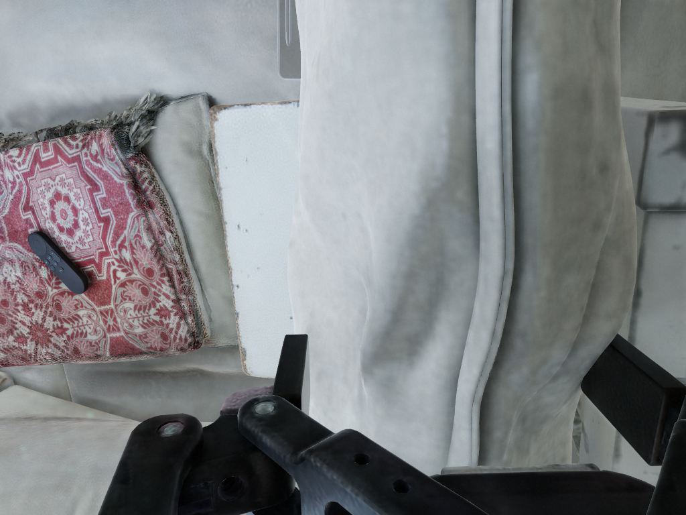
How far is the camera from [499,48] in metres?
0.11

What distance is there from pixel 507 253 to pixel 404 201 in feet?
0.09

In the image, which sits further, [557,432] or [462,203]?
[557,432]

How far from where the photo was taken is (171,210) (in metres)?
0.70

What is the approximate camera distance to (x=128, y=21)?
2.223 feet

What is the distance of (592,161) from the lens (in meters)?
0.12

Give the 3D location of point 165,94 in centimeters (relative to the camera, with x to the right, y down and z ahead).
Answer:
(-25.1, -23.0, 71.4)

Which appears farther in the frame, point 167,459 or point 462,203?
point 462,203

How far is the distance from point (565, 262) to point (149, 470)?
98mm

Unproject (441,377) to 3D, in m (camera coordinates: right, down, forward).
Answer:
(0.025, 0.030, 0.126)

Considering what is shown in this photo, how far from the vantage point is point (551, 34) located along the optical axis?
107 mm

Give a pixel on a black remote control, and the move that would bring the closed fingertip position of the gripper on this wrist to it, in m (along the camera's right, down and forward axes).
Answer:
(67, 275), offset (-0.431, -0.002, 0.562)

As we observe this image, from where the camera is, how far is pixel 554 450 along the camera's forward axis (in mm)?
171

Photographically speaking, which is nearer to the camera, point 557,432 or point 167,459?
point 167,459

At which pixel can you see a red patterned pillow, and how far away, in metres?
[125,237], 0.698 metres

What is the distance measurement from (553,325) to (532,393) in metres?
0.02

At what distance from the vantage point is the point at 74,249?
0.72 meters

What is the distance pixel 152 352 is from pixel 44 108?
42.2 centimetres

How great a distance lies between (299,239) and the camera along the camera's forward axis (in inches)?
7.29
